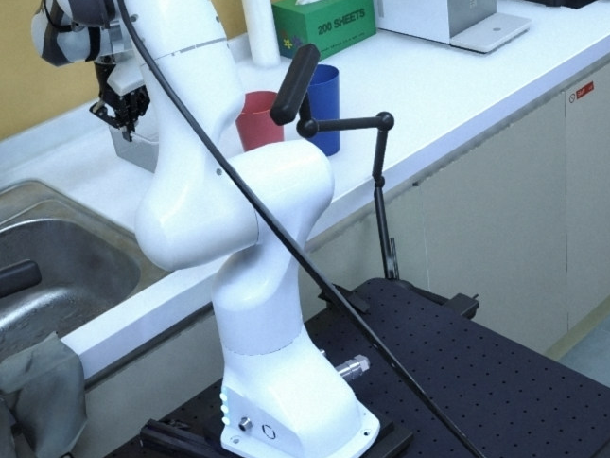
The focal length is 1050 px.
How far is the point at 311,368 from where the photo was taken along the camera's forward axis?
1.370 m

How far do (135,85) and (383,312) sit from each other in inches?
22.23

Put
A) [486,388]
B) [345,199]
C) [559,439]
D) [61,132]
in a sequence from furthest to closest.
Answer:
1. [61,132]
2. [345,199]
3. [486,388]
4. [559,439]

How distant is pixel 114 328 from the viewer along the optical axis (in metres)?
1.560

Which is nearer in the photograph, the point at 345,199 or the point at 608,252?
the point at 345,199

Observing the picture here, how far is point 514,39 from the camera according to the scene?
2.279 meters

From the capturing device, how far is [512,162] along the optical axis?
2.158 meters

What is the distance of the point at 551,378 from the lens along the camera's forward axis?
150.3 cm

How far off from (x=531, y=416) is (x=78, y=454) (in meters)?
0.671

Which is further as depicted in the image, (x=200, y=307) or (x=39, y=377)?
(x=200, y=307)

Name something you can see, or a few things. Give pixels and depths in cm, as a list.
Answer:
- grey green cloth (57, 412): 151.4 cm
- paper towel roll (270, 57): 230.9 cm

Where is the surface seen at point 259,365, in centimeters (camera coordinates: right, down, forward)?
(-5.7, 17.4, 135.0)

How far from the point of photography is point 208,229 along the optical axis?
4.007 ft

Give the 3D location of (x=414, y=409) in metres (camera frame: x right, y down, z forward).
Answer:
(0.156, 0.255, 1.492)

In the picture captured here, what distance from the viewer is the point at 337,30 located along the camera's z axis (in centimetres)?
231.6

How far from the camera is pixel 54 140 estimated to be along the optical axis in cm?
209.7

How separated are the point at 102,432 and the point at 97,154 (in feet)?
2.105

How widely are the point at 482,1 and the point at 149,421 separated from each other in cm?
128.0
